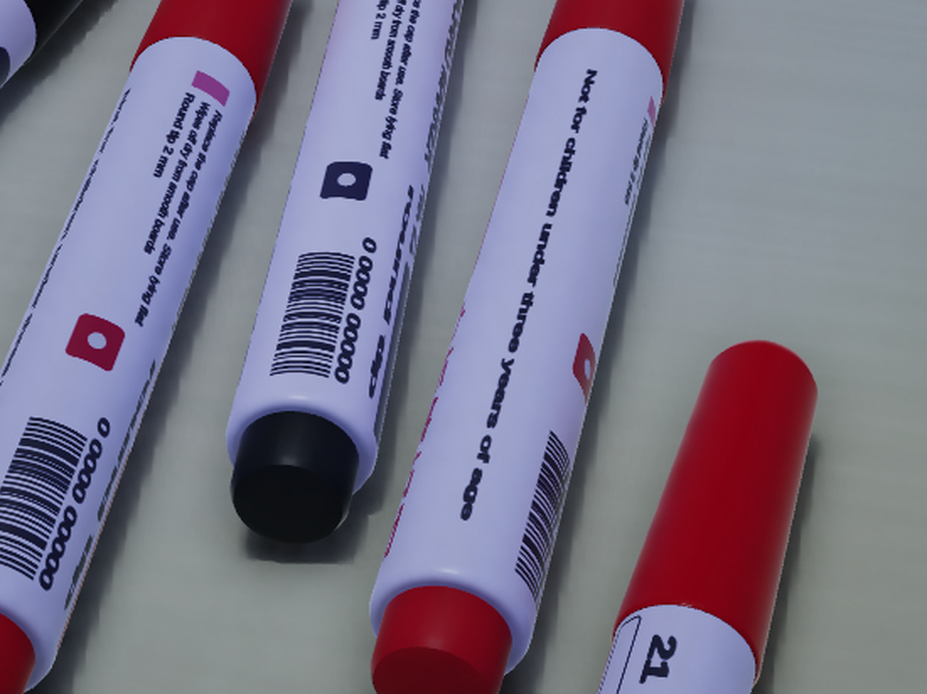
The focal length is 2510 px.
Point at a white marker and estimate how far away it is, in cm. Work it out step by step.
Position in the image: (54, 389)
Endpoints: (8, 352), (148, 403)
Span in pixels = sqrt((148 - 8)**2 + (403 - 352)**2) = 149 px
True span ~ 1.7 cm
Depth = focal length * true span / span in pixels = 2510 * 1.7 / 149 = 28.6 cm
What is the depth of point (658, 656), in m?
0.244
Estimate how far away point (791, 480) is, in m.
0.268
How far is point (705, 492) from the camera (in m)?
0.262
